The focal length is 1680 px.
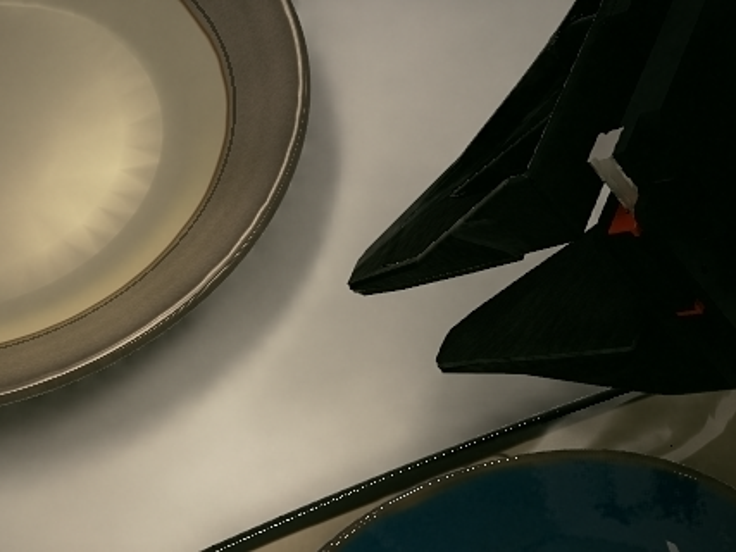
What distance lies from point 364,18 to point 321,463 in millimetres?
174

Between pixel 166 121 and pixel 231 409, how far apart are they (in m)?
0.11

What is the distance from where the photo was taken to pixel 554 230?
38.8cm

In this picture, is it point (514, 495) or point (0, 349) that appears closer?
point (514, 495)

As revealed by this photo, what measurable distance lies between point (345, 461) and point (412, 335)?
47 mm

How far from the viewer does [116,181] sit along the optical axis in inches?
21.17

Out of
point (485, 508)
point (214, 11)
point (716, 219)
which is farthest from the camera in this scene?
point (214, 11)

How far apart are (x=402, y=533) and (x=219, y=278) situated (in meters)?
0.10

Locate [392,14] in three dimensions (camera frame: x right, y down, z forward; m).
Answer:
(0.008, -0.091, 0.584)

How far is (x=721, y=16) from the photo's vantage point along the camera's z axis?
0.40m

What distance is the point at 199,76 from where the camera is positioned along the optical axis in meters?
0.55

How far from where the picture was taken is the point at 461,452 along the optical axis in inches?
18.17

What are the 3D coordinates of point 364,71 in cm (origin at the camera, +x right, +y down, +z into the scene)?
(-0.1, -6.9, 57.0)

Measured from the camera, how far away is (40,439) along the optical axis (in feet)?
1.62

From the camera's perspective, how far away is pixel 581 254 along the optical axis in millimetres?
453

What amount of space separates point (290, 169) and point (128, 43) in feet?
0.32

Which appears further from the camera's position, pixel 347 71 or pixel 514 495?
pixel 347 71

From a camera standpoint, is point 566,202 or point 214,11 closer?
point 566,202

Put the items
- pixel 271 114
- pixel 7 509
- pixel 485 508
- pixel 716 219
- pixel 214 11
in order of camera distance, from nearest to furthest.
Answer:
pixel 716 219 → pixel 485 508 → pixel 7 509 → pixel 271 114 → pixel 214 11

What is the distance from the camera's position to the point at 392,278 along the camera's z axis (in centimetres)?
42.9

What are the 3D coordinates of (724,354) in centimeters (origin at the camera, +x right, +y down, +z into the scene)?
(8.7, 1.9, 41.2)

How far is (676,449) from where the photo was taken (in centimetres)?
46.8

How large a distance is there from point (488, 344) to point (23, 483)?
0.471 feet
